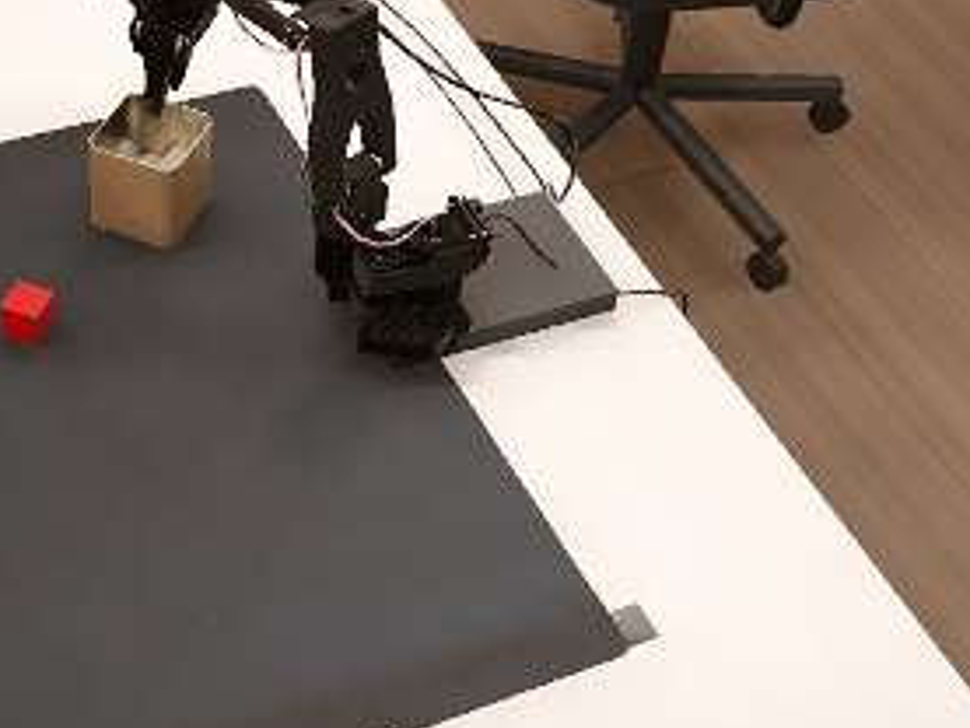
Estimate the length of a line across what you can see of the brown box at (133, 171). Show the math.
Actual size ≈ 9.4 cm
Edge pixels: (91, 171), (209, 171)
Size in pixels = 209 - 91 = 118 px
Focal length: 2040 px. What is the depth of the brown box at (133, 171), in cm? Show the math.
Distance from the camera = focal length · actual size / size in pixels = 2040 · 9.4 / 118 = 162.5 cm
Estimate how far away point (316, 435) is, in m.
1.46
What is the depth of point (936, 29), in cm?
316.7
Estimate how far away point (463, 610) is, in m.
1.36
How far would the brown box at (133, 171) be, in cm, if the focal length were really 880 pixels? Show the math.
Distance from the camera = focal length · actual size / size in pixels = 880 · 9.4 / 118 = 70.1 cm
